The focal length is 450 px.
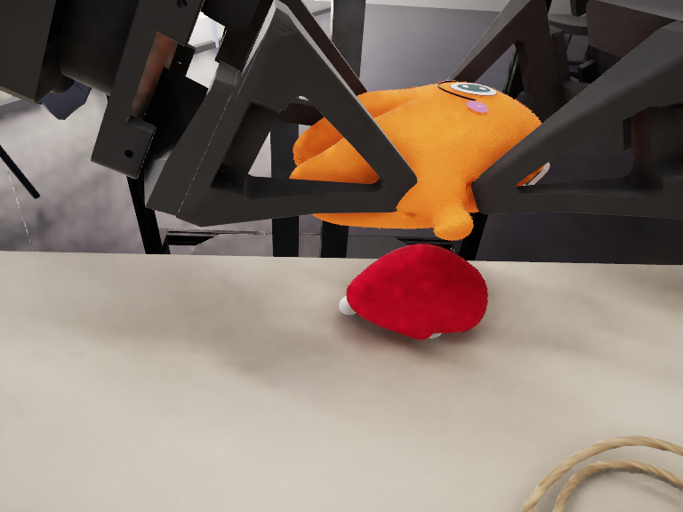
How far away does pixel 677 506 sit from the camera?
0.608 ft

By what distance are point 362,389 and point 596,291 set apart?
0.584 ft

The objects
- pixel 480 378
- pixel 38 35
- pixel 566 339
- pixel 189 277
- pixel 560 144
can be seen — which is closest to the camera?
pixel 38 35

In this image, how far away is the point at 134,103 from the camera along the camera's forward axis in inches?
5.08

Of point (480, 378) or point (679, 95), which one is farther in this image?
point (480, 378)

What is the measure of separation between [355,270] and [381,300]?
2.30 inches

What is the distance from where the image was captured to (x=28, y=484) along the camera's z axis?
0.18 metres

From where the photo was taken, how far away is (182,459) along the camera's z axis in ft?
0.62

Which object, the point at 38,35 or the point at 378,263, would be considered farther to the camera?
the point at 378,263

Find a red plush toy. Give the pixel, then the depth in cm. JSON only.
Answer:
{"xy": [423, 300], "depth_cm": 23.3}

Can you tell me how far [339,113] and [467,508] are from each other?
15.9 cm

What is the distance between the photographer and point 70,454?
0.19 m

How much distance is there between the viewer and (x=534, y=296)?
287mm

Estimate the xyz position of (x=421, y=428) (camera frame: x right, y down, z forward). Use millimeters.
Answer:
(36, 79, 207)

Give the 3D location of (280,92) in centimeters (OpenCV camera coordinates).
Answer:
(-1.6, -4.4, 12.0)

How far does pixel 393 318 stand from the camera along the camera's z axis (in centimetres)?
23.9

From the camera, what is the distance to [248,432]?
0.20m

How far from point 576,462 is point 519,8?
0.647ft
